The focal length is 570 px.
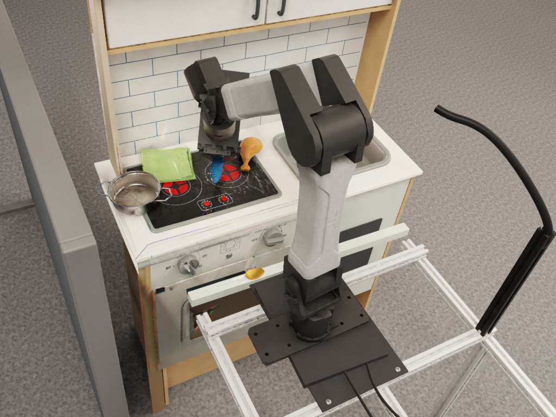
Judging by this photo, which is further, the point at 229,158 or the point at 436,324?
the point at 436,324

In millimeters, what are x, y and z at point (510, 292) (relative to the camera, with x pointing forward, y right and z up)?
(895, 363, -131)

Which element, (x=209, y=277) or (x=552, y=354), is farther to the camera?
(x=552, y=354)

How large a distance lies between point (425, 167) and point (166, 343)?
1410 millimetres

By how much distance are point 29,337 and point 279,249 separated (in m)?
0.838

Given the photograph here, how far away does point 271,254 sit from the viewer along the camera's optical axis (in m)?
1.232

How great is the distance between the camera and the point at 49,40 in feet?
8.807

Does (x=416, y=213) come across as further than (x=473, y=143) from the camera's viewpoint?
No

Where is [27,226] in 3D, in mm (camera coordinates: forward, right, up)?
(1885, -825, -58)

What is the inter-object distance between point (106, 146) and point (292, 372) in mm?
1150

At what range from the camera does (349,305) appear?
3.213 ft

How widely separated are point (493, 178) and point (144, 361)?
1.528 meters

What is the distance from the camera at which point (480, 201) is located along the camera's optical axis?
2.193 meters

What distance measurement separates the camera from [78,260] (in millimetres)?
751

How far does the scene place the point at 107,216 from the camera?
1950 millimetres

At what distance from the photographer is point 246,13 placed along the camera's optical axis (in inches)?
41.10

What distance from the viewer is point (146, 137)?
120.9 centimetres
